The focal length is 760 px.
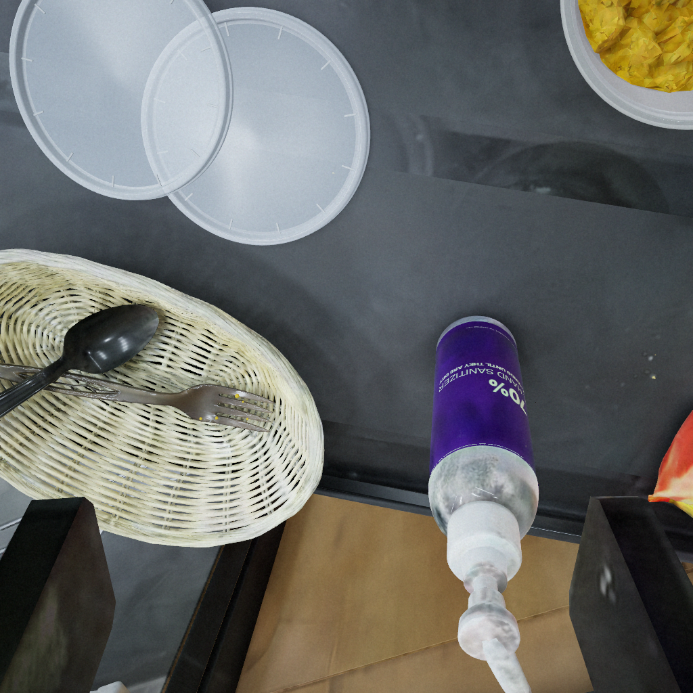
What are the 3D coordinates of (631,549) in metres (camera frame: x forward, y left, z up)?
(0.084, -0.032, -0.023)

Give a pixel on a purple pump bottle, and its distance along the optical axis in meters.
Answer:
(470, 352), 0.384 meters

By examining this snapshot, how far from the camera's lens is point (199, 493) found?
46.7 centimetres

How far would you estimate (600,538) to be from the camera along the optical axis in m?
0.091

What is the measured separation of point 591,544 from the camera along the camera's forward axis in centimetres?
9.4

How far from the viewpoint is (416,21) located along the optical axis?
36.3cm

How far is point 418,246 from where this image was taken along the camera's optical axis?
0.413 meters

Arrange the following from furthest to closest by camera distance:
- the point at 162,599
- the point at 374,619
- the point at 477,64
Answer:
the point at 162,599 → the point at 374,619 → the point at 477,64

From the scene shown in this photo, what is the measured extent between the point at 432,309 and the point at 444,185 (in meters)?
0.071

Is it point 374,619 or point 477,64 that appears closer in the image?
point 477,64

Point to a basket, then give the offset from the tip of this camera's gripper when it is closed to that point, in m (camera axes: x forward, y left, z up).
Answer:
(14, 277), offset (0.315, 0.182, 0.061)

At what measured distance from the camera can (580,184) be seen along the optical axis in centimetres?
38.7

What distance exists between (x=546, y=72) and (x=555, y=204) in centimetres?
6.5

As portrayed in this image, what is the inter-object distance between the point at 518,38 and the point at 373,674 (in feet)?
1.866

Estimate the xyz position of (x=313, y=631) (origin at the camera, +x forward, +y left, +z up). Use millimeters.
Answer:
(798, 35, -299)

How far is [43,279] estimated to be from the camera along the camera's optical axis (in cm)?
42.7

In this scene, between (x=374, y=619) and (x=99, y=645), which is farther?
(x=374, y=619)

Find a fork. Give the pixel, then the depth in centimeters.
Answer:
(206, 403), 45.6 centimeters

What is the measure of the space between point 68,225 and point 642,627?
41.5 centimetres

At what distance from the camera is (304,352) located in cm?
45.1
